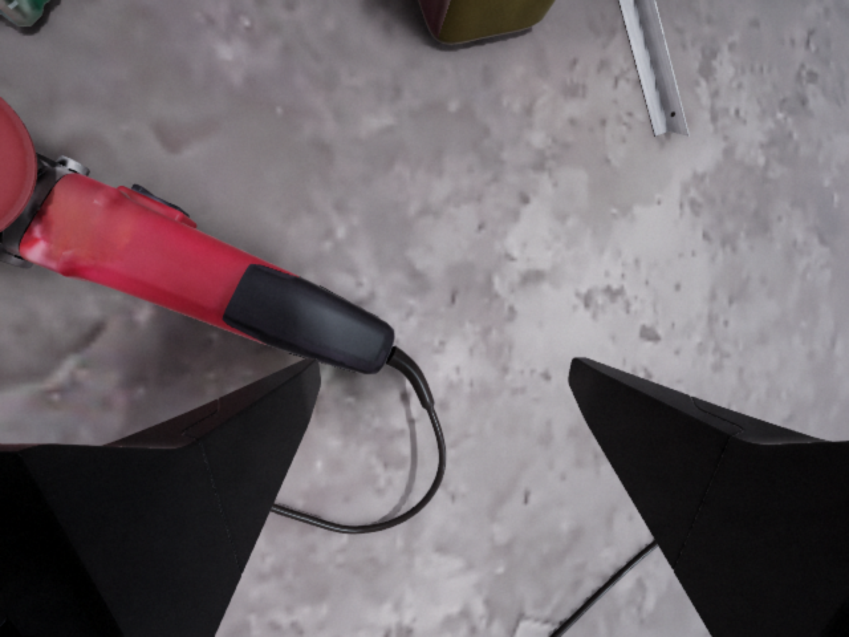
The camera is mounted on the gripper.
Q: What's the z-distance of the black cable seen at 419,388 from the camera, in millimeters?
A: 224
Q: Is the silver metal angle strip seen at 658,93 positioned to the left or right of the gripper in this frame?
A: right
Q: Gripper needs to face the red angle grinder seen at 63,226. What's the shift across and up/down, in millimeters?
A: 192 left, 44 up
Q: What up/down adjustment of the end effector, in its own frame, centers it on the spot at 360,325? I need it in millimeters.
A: 21 down
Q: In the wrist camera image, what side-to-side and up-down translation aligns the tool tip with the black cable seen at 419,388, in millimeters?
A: 10 left, 69 down
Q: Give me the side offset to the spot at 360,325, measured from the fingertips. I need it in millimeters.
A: 49 left
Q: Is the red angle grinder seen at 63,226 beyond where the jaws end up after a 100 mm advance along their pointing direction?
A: nope
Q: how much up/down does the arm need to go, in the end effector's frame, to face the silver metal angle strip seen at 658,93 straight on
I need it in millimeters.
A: 158 up
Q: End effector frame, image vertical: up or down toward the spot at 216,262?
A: up
